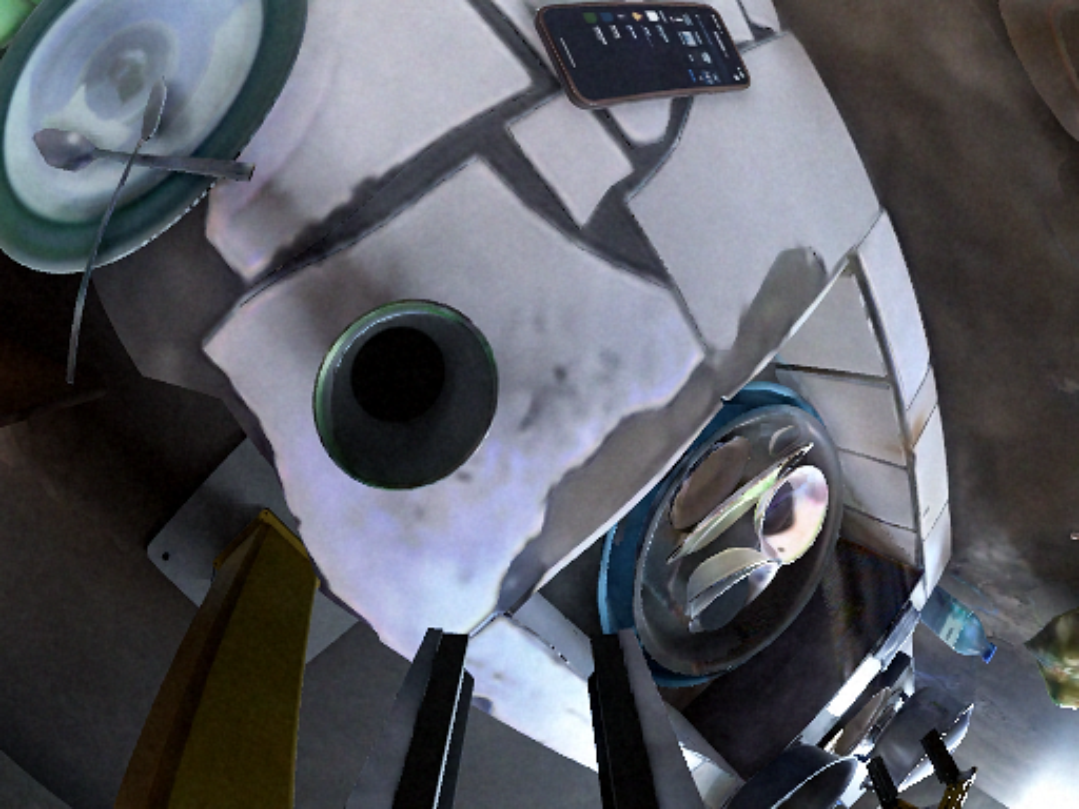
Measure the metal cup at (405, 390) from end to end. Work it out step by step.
True size ≈ 6.3 cm
Opposite edges: (405, 299), (405, 490)
Size in the image = 490 - 299 = 191 px
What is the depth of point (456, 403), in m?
0.21
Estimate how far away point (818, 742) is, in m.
0.55
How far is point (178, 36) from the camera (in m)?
0.16
